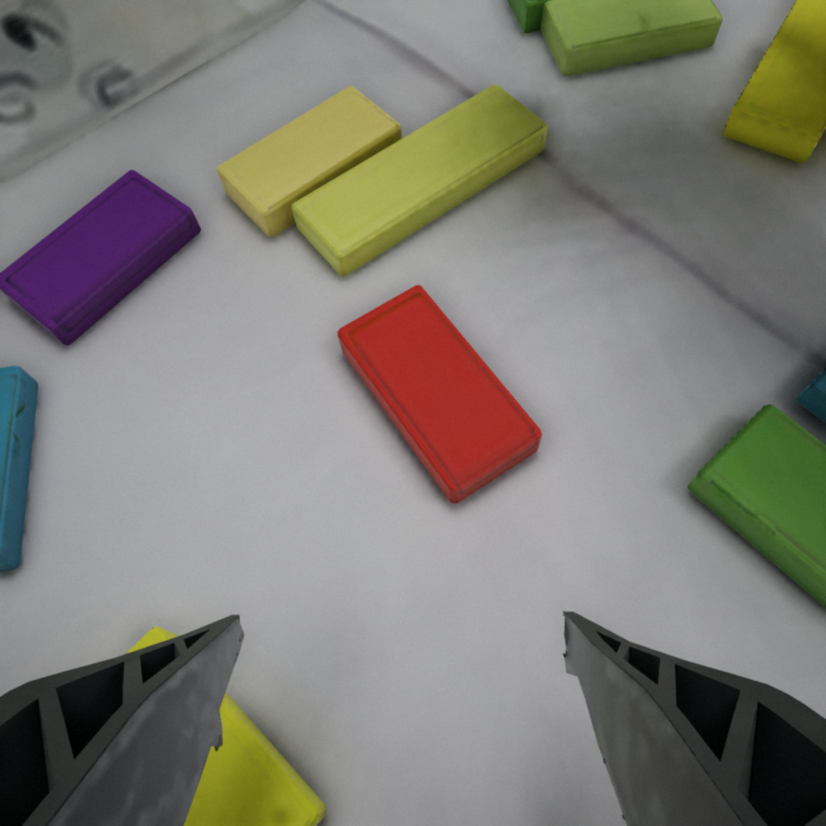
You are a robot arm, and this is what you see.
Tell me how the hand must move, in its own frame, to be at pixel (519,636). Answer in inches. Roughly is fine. right: 1 / down: 1 / forward: 2
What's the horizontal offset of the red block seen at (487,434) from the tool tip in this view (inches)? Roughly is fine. right: 1
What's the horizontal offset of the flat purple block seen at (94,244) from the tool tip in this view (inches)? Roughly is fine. left: 4
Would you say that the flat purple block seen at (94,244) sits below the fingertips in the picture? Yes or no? No.
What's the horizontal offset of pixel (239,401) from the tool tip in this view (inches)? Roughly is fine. left: 2
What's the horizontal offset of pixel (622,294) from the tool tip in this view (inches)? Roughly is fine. right: 3
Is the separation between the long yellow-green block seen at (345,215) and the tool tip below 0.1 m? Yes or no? No.
